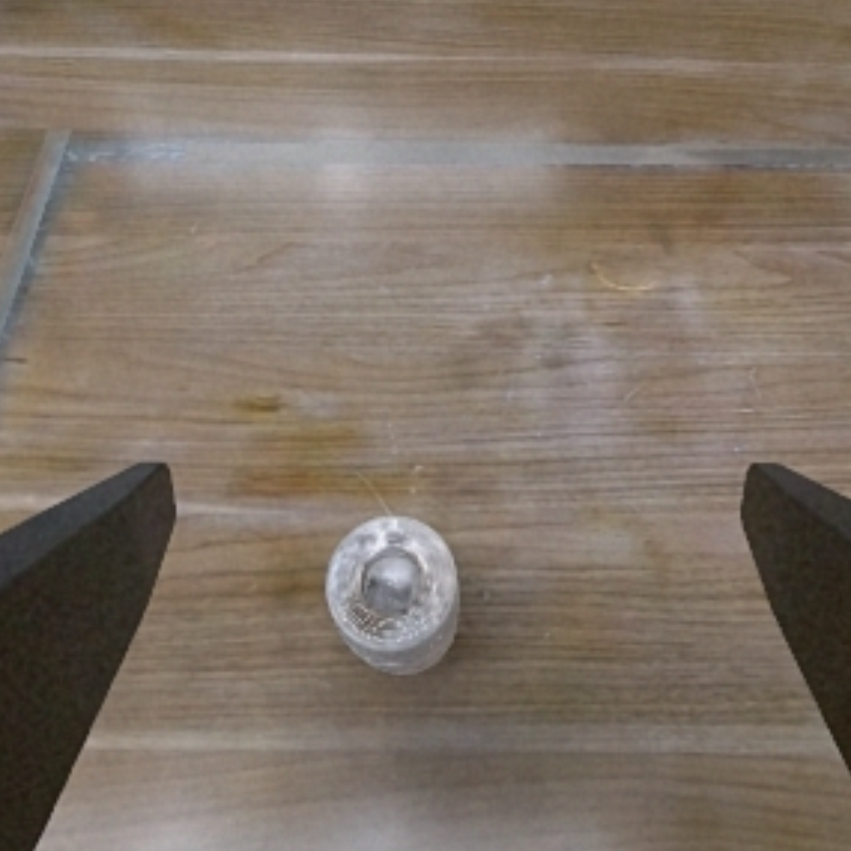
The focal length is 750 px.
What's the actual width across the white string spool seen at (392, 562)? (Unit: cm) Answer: approximately 4.9 cm
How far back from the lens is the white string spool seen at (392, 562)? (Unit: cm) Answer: approximately 28.3 cm
